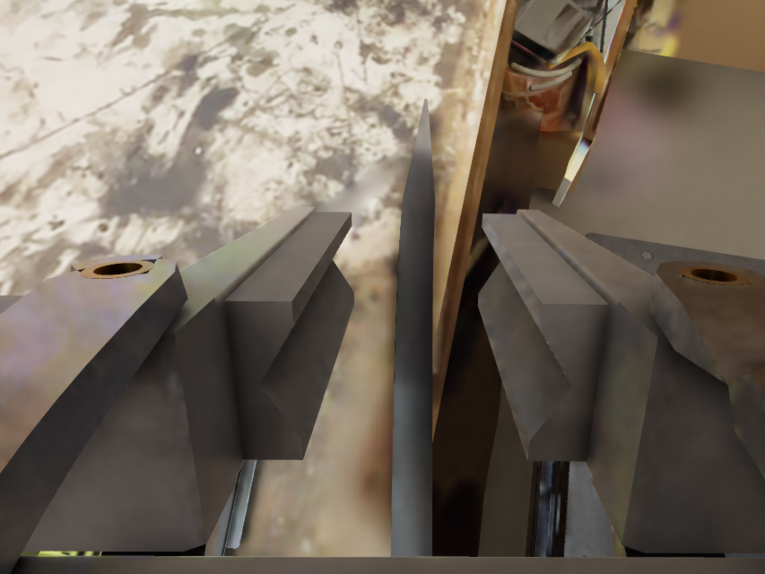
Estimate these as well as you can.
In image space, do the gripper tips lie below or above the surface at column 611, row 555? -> above
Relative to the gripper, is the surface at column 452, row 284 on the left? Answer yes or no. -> no
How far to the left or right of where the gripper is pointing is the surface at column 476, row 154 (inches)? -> right 2.3 inches
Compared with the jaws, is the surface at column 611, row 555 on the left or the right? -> right
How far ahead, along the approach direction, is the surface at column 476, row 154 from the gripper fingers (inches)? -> approximately 16.0 inches
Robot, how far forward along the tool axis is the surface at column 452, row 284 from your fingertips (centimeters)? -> approximately 31.8 centimeters
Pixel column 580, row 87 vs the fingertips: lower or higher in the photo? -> higher
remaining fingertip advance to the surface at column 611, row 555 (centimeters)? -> approximately 19.4 centimeters
